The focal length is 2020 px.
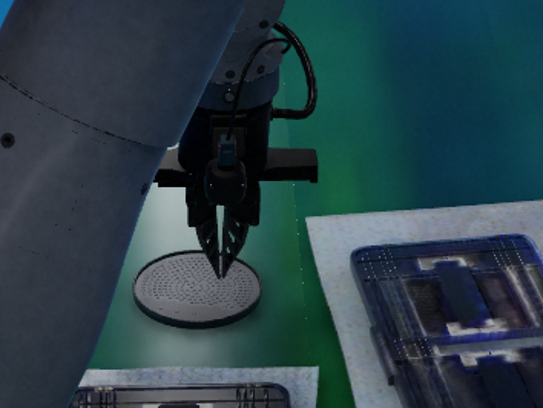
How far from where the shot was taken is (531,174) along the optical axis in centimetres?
175.0

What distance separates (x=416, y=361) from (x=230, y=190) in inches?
7.63

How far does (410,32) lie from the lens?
197.5 centimetres

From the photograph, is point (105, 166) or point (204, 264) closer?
point (105, 166)

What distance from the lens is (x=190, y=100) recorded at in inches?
30.57

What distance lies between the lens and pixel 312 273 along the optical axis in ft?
5.287

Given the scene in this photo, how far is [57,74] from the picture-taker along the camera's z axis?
753mm

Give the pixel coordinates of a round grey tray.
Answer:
(195, 287)

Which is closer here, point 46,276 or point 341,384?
point 46,276

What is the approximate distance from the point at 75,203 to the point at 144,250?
0.867m

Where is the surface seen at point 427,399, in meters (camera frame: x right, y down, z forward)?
(0.112, 0.141, 1.457)

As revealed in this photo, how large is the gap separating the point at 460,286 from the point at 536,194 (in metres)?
0.183

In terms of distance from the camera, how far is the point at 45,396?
2.573 feet

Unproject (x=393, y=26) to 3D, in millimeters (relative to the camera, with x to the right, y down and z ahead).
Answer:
(120, -174, 1986)

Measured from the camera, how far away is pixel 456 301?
1555 millimetres

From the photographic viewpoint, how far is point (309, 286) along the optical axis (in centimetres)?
159.6

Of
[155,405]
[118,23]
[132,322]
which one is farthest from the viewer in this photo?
[132,322]

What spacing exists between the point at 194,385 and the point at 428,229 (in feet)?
0.978
